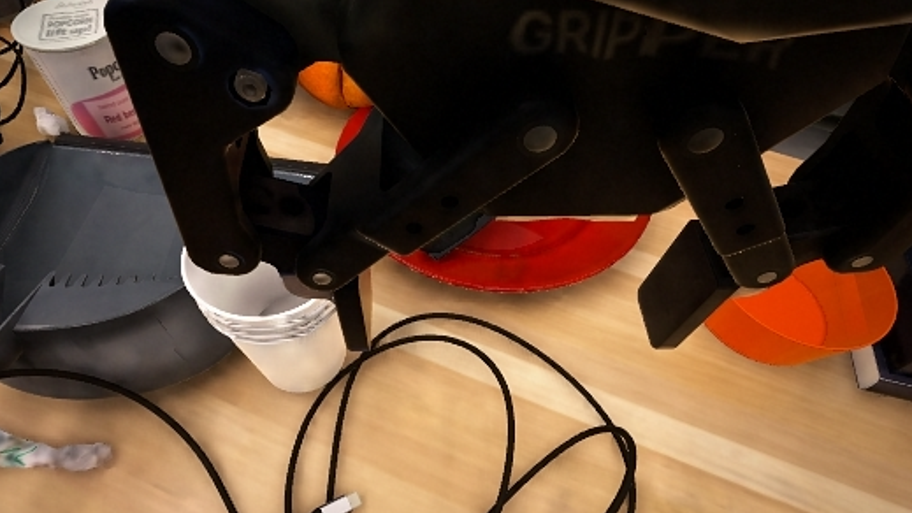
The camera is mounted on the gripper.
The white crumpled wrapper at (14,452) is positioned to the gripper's left.
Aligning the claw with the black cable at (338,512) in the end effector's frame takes 68 mm left and 30 mm down.
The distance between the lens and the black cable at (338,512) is 278 mm.
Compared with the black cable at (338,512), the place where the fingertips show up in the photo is higher.
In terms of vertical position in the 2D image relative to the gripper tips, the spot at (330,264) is further up.
